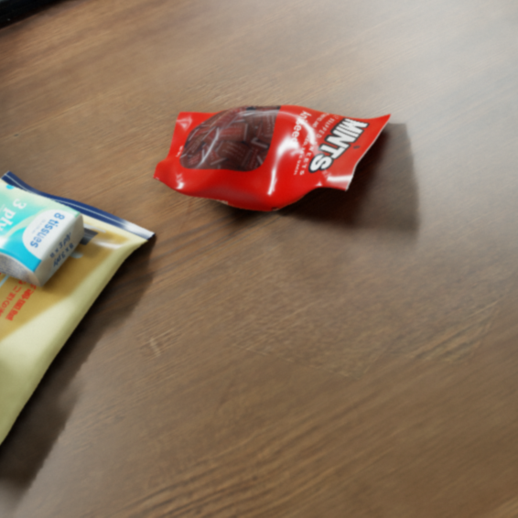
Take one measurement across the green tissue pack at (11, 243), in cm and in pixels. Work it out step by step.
Real span ~ 5.7 cm
Opposite edges: (1, 273), (30, 193)
Span in pixels = sqrt((30 - 1)**2 + (273 - 193)**2) = 85 px
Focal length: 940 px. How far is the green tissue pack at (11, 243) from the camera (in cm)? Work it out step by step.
Distance = focal length * real span / span in pixels = 940 * 5.7 / 85 = 63.0 cm
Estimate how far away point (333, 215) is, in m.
0.632
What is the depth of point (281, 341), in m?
0.575
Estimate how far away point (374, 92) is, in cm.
70.1
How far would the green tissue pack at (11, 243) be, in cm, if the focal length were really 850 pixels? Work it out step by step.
Distance = focal length * real span / span in pixels = 850 * 5.7 / 85 = 57.0 cm
